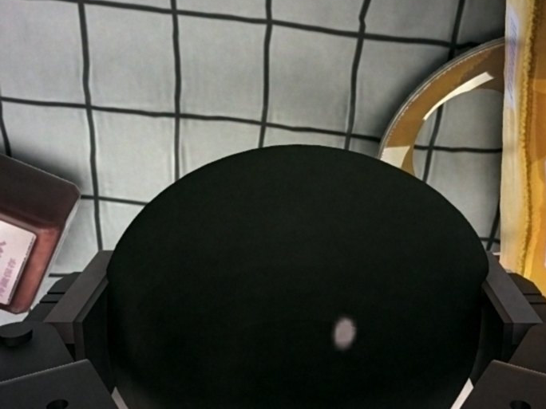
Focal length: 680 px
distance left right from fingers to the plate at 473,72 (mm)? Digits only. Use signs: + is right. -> +70
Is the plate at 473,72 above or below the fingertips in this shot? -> above
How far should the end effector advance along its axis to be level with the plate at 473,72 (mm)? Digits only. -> 133
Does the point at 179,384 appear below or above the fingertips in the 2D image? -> below
